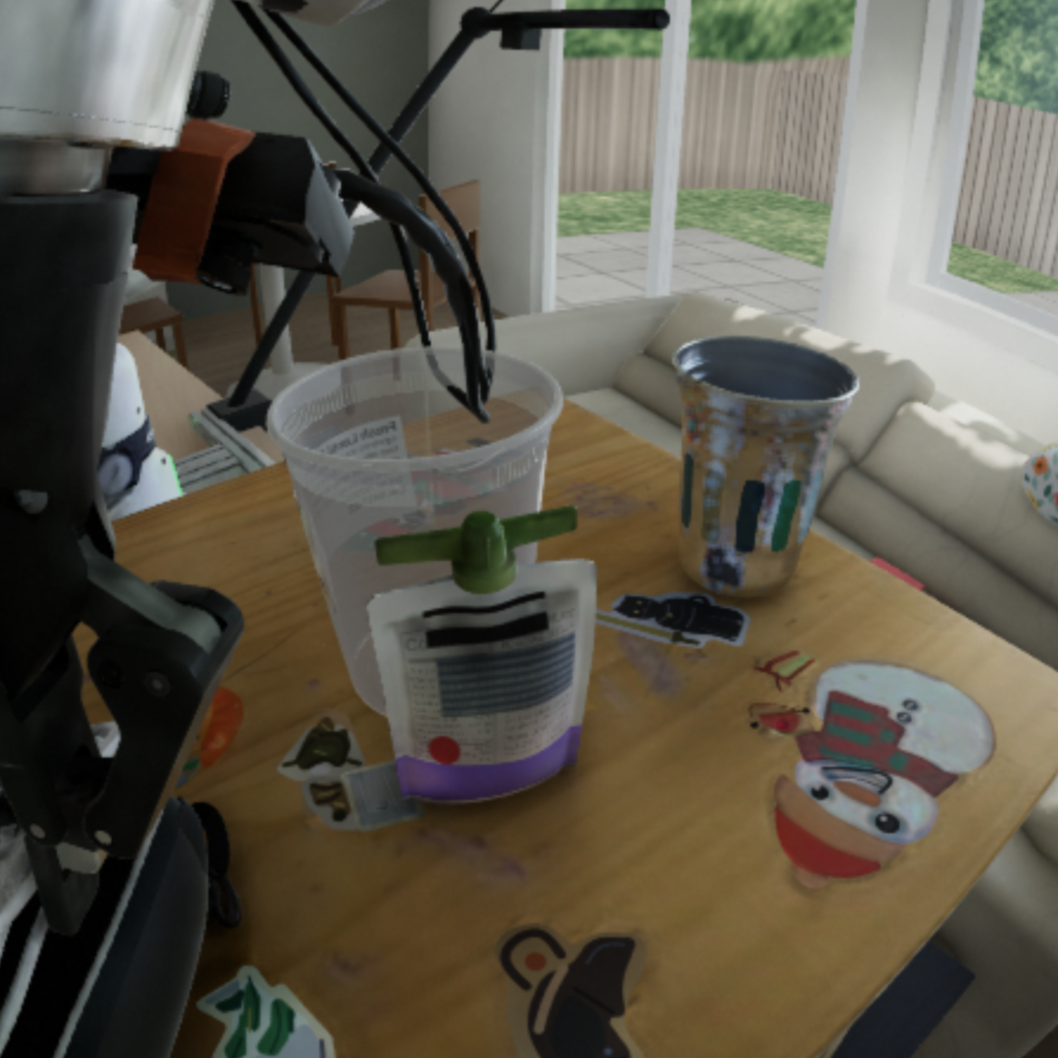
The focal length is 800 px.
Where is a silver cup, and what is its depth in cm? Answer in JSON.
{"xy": [765, 427], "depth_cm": 36.8}
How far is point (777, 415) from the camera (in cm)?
36.1
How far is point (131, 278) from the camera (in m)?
0.653
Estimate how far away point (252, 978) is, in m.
0.234
